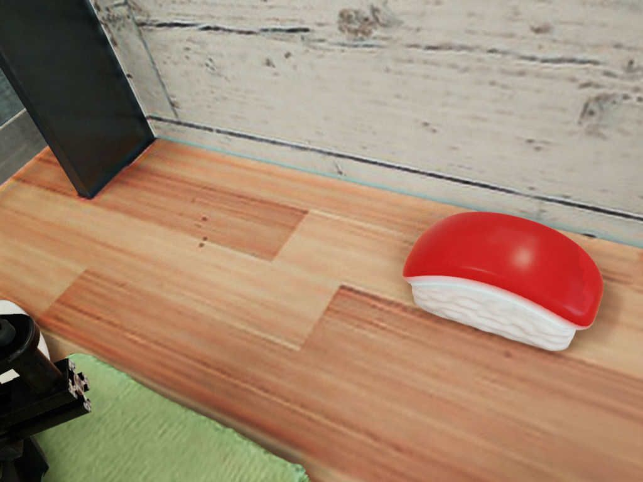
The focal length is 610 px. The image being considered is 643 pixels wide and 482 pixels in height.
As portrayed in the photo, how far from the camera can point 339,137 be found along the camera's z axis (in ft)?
0.774

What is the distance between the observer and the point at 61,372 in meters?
0.139

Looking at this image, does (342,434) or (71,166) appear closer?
(342,434)

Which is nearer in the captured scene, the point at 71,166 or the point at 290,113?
the point at 290,113

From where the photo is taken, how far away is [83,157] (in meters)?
0.269

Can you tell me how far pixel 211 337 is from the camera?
211mm

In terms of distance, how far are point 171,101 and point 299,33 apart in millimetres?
91

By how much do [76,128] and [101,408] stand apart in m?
0.129

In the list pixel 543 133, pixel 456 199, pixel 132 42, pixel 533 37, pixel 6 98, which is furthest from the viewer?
pixel 6 98

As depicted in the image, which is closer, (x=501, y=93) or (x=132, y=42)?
(x=501, y=93)

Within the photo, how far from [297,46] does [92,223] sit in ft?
0.403

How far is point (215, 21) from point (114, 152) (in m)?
0.092

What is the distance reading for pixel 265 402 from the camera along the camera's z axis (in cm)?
18.9

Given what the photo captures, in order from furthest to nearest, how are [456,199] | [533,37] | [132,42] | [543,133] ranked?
1. [132,42]
2. [456,199]
3. [543,133]
4. [533,37]

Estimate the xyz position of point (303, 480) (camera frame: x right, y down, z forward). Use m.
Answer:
(-0.005, 0.063, 0.161)

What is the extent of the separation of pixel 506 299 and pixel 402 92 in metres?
0.078

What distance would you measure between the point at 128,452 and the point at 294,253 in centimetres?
9.1

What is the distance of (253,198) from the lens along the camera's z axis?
257mm

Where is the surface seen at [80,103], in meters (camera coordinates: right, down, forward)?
(-0.104, -0.059, 0.261)

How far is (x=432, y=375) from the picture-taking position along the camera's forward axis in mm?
184

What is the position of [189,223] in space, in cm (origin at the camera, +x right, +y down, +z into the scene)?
(-5.5, -0.7, 25.4)

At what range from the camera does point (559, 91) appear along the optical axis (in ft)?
0.574

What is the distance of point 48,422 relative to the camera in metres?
0.139
